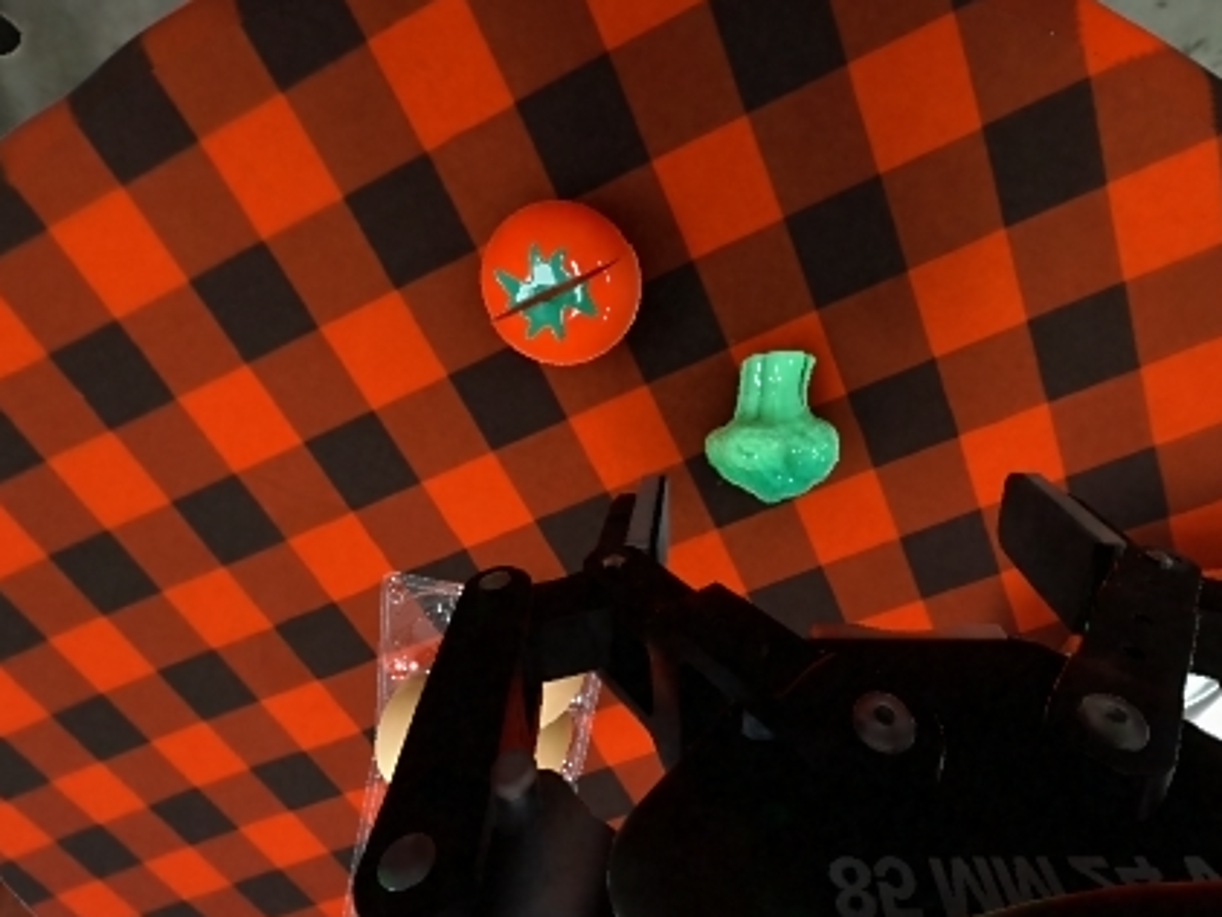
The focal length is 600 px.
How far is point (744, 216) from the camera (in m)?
0.24
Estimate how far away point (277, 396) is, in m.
0.27
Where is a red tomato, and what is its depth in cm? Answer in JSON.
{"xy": [547, 251], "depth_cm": 20.4}
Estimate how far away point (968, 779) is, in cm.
7.0
